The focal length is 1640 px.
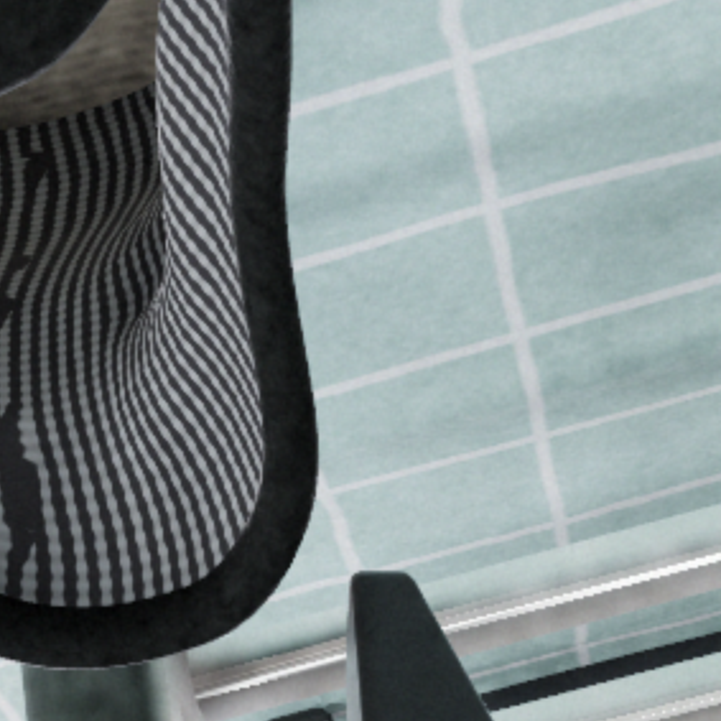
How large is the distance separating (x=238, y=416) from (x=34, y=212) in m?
0.053

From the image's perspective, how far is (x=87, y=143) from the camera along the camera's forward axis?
203 millimetres

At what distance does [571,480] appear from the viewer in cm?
36.6

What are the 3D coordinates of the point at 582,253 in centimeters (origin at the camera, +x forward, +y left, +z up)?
(29.8, -4.0, 1.9)

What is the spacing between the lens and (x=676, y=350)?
325 millimetres

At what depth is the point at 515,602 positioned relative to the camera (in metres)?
0.246

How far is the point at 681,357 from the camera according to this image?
1.074ft

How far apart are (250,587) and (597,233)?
15.2 centimetres

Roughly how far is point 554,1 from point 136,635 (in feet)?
0.416

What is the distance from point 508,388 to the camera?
0.325 m

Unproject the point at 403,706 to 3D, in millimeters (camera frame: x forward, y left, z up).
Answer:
(100, -3, -21)

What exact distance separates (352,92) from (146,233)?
0.082m

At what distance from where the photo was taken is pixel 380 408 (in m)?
0.322

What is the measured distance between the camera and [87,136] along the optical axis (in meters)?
0.204

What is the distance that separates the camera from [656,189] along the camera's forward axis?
28.7cm

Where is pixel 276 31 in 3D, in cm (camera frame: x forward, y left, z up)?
(13.1, 0.7, 2.7)
